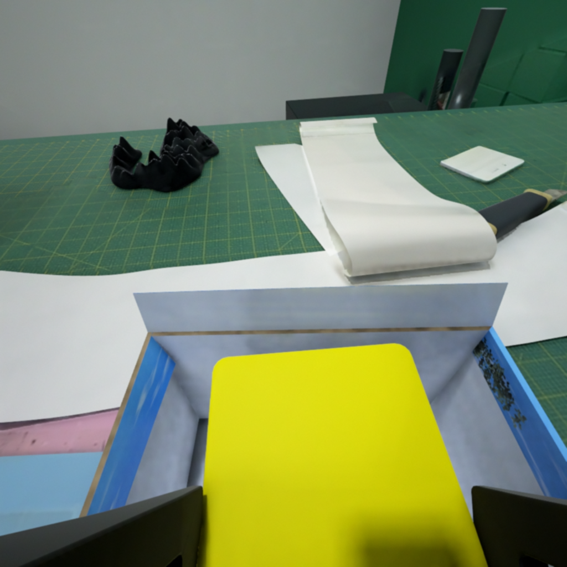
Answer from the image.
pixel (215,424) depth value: 0.087 meters
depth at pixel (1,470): 0.168 meters
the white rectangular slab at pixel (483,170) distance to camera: 0.409 meters
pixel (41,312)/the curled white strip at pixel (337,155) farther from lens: the curled white strip at pixel (337,155)
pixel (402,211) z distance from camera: 0.312 meters
